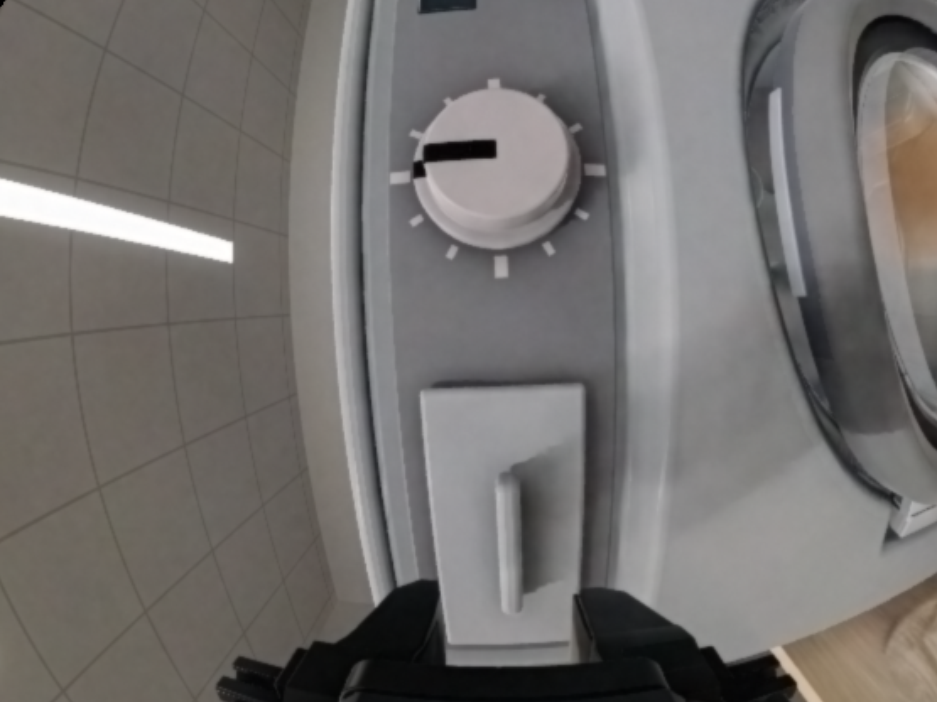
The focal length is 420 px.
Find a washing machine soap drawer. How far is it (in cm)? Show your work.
Location: (487, 517)
Edge pixels: (430, 517), (583, 512)
Size in the image = sqrt((583 - 430)^2 + (517 - 512)^2) = 153 px
Real size: about 4.9 cm
Distance from the camera = focal length * real size / size in the image = 420 * 4.9 / 153 = 13.5 cm
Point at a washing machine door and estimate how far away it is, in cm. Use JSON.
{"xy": [882, 282], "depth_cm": 10.4}
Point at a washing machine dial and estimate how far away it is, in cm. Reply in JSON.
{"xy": [475, 176], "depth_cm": 10.2}
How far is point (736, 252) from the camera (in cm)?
10.7
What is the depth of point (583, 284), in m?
0.124
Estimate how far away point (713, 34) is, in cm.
9.8
